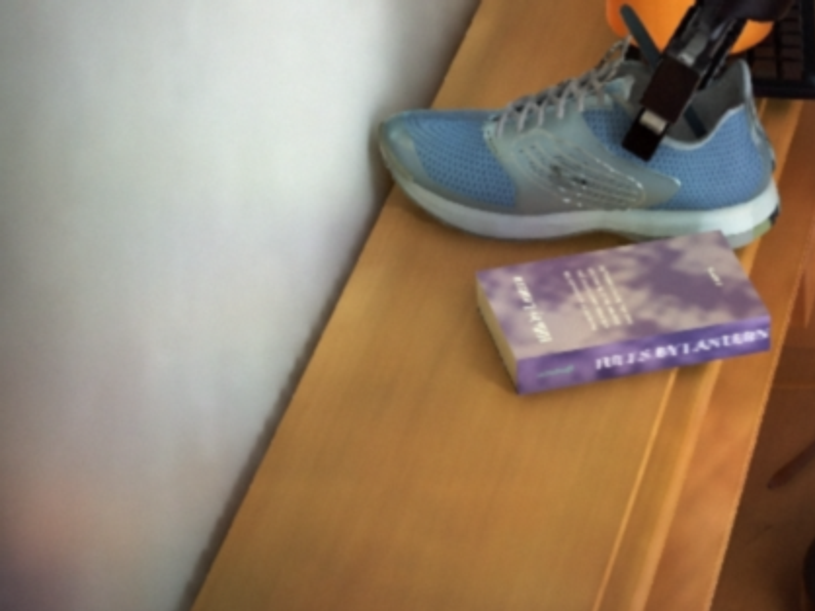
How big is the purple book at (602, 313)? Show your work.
Actual size ~ 16.9 cm
Endpoints: (489, 334), (754, 287)
Apparent size = sqrt((754 - 489)**2 + (334 - 287)**2) = 269 px
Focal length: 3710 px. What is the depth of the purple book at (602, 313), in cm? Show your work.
Distance from the camera = focal length * actual size / apparent size = 3710 * 16.9 / 269 = 233.1 cm
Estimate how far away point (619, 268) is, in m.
2.35
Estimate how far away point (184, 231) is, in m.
2.10
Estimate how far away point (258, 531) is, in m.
2.18
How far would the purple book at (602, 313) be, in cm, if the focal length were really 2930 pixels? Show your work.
Distance from the camera = focal length * actual size / apparent size = 2930 * 16.9 / 269 = 184.1 cm
